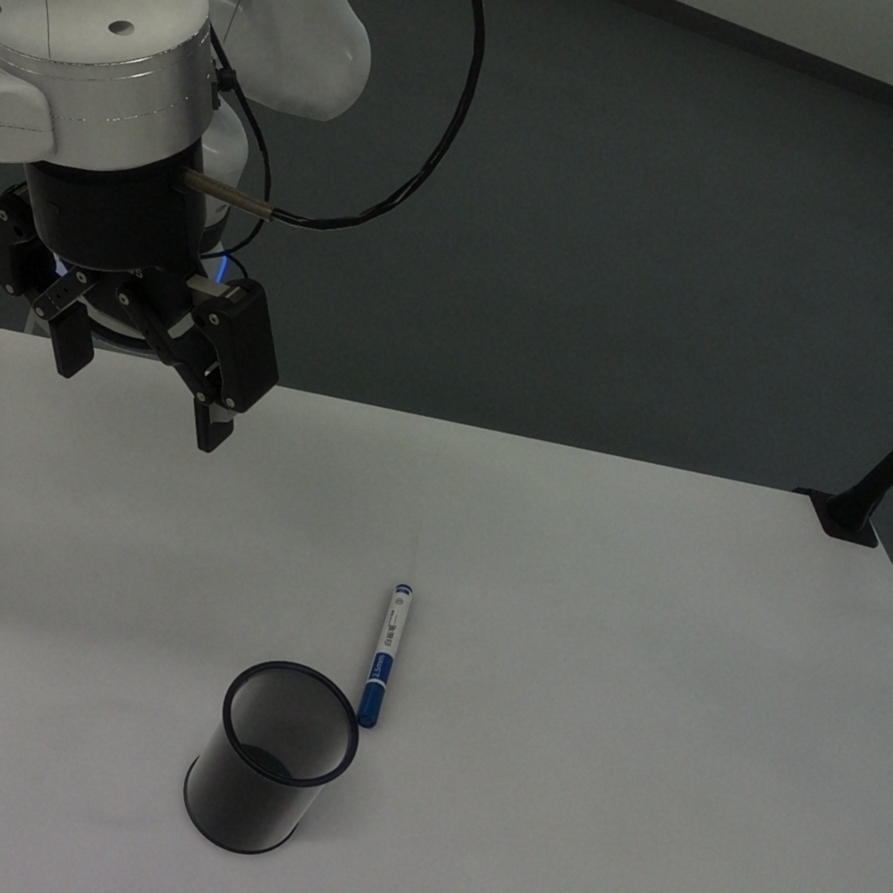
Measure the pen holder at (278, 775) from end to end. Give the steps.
Actual size ≈ 13.1 cm
Endpoints: (227, 850), (317, 670)
Apparent size = √((317 − 227)² + (850 − 670)²) = 201 px
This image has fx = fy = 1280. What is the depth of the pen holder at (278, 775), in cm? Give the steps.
Depth = focal length × actual size / apparent size = 1280 × 13.1 / 201 = 83.4 cm
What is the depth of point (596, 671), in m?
1.106
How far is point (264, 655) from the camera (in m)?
0.965
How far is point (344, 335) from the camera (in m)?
2.554
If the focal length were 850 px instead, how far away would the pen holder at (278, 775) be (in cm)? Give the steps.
Depth = focal length × actual size / apparent size = 850 × 13.1 / 201 = 55.4 cm
